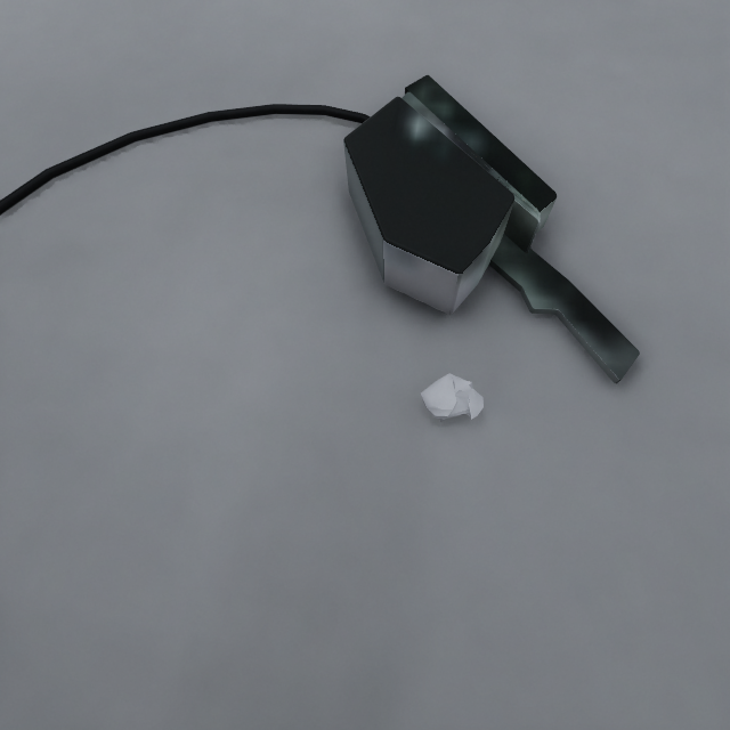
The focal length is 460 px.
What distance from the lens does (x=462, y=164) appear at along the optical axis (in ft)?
0.604

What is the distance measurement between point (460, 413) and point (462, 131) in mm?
128

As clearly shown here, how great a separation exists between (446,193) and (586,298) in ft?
0.233

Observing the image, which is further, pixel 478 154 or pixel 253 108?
pixel 253 108

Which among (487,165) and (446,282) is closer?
(446,282)

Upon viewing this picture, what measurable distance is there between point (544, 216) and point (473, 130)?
0.052 m

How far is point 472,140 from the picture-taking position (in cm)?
20.3

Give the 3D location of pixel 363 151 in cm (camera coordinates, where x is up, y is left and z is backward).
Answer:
(8.8, 0.1, -19.0)

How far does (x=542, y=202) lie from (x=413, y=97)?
3.12 inches

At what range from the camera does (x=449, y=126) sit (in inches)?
8.17

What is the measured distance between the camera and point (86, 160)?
23.5cm

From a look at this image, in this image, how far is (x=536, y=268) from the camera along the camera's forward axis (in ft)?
0.633

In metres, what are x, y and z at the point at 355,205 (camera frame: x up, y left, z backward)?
(0.074, 0.004, -0.212)

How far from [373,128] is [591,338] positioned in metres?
0.125

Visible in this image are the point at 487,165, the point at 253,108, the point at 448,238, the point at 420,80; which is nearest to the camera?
the point at 448,238

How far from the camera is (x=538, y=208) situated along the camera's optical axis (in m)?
0.186

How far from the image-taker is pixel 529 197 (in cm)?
18.8

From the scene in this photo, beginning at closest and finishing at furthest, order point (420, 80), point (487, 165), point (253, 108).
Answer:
1. point (487, 165)
2. point (420, 80)
3. point (253, 108)

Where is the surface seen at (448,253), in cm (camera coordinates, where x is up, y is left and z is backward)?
(4.0, -3.0, -16.7)

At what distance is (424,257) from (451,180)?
0.038m

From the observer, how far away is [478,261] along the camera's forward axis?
17.1 cm

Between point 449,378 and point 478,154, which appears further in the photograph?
point 478,154

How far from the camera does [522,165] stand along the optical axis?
0.642ft
